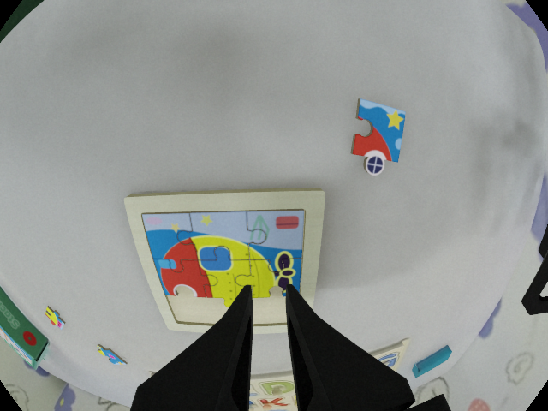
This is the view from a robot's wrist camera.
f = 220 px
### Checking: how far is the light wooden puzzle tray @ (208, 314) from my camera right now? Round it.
14 cm

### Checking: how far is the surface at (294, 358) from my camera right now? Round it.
8 cm

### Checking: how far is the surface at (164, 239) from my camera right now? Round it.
11 cm

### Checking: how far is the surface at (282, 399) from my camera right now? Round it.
20 cm

